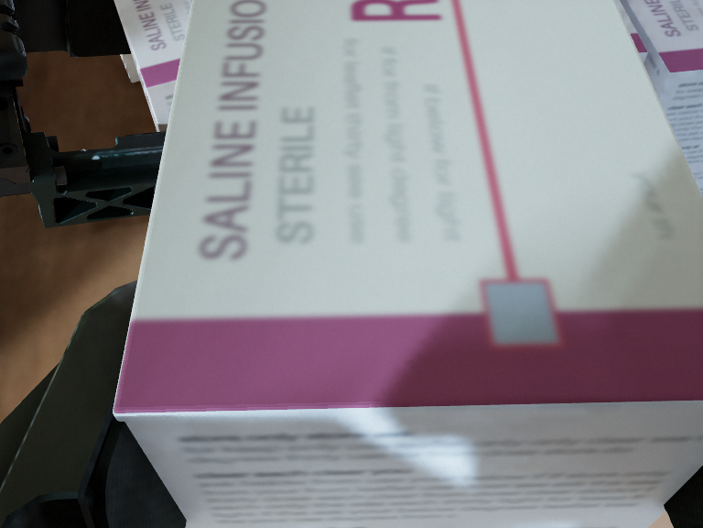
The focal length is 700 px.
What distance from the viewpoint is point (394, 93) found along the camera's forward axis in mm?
89

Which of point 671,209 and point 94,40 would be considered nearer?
point 671,209

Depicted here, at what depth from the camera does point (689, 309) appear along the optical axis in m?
0.07

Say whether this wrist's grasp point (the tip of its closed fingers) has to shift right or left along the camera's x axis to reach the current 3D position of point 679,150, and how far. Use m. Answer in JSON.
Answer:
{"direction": "right", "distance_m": 0.030}

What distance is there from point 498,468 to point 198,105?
5.6 centimetres

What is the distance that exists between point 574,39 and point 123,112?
1.066 feet

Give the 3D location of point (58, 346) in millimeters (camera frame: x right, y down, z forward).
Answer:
(-123, 35, 294)

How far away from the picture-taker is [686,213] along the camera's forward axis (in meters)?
0.08

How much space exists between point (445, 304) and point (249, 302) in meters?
0.02

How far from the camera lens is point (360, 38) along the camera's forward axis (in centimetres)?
9.6

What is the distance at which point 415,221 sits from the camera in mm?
76

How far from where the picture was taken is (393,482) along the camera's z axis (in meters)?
0.08

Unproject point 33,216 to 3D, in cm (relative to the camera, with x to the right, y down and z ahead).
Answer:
(-15.3, -2.3, 33.6)

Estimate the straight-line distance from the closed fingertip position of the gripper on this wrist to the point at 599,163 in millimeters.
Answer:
37

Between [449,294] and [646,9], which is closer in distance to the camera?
[449,294]

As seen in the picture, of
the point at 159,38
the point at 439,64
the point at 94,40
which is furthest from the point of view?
the point at 94,40

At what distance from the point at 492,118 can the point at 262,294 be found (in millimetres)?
37

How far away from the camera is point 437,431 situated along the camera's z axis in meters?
0.07

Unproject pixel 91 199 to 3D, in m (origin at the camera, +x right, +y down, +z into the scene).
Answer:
(-0.081, -0.020, 0.217)

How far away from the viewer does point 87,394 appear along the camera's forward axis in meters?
0.07

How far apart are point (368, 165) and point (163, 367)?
1.29 inches

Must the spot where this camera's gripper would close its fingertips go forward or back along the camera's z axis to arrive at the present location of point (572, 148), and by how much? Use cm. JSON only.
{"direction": "back", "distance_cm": 2.6}

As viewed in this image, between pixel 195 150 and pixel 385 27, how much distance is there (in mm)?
34

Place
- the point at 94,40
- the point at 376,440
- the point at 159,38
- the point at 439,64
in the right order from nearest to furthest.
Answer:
the point at 376,440 < the point at 439,64 < the point at 159,38 < the point at 94,40

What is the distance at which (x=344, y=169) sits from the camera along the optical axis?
81 millimetres

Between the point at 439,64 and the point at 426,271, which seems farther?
the point at 439,64

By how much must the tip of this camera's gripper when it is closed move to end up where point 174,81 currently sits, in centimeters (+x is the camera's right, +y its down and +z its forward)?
(-6.4, -6.0, 11.2)
